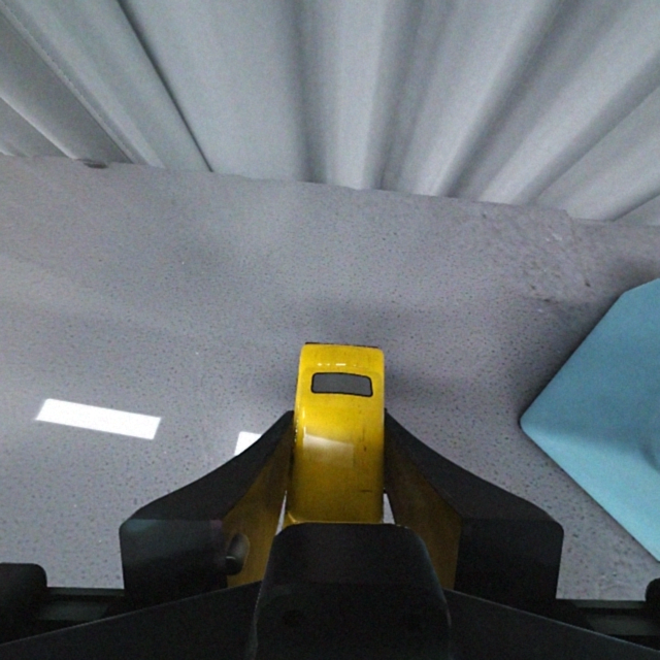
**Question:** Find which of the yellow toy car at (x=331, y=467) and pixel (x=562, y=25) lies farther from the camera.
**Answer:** Probably pixel (x=562, y=25).

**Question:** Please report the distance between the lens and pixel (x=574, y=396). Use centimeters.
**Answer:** Depth: 16.1 centimeters.

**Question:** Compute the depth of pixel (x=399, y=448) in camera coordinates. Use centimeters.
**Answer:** Roughly 7.1 centimeters.

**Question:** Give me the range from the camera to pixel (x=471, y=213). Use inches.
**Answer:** Roughly 10.4 inches from the viewpoint.

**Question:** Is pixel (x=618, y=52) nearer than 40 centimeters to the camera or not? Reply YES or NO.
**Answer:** YES

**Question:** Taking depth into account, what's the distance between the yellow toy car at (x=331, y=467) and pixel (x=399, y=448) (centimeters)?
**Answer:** Looks like 2.6 centimeters.

